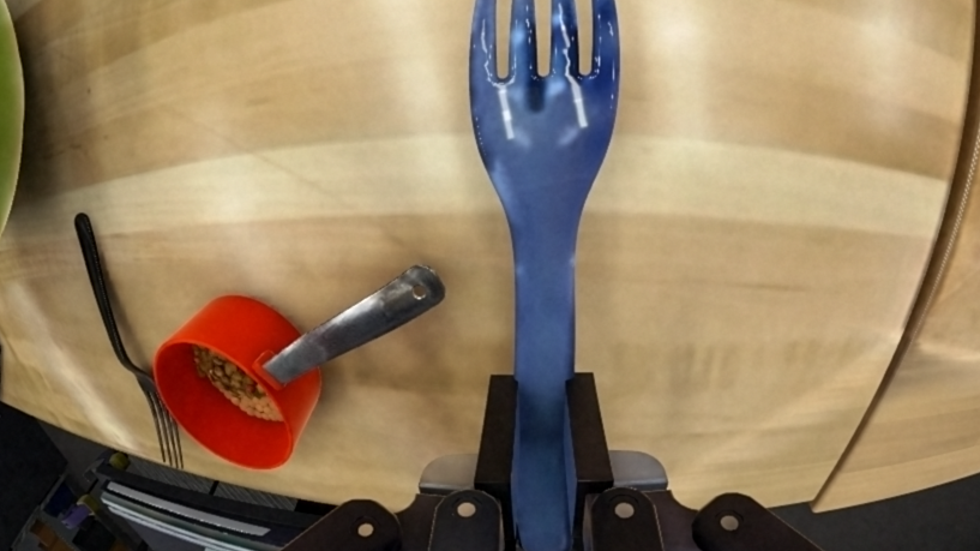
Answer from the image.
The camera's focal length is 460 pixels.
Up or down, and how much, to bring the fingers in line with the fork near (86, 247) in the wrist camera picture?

Up 1.3 in.

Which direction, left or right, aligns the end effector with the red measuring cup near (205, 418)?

Left.

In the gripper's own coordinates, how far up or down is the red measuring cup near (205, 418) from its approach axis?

Down 2.0 in.

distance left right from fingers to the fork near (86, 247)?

Left 9.2 in.

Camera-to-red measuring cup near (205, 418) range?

6.8 in.

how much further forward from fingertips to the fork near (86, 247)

2.1 in.

